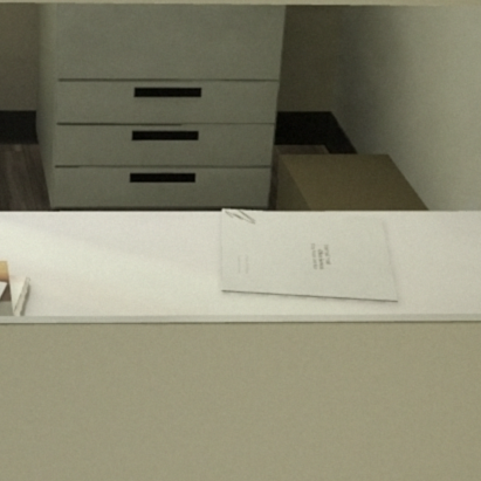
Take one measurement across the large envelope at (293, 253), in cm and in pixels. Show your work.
Real size ~ 23.7 cm
Edge pixels: (221, 250), (389, 259)
Size in the image = sqrt((389 - 221)**2 + (259 - 250)**2) = 168 px
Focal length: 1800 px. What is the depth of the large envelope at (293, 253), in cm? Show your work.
Distance = focal length * real size / size in the image = 1800 * 23.7 / 168 = 253.9 cm
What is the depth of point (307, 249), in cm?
255.3
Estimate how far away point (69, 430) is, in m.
2.15
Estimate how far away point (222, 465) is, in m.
2.18
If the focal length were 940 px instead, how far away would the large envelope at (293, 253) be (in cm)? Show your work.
Distance = focal length * real size / size in the image = 940 * 23.7 / 168 = 132.6 cm
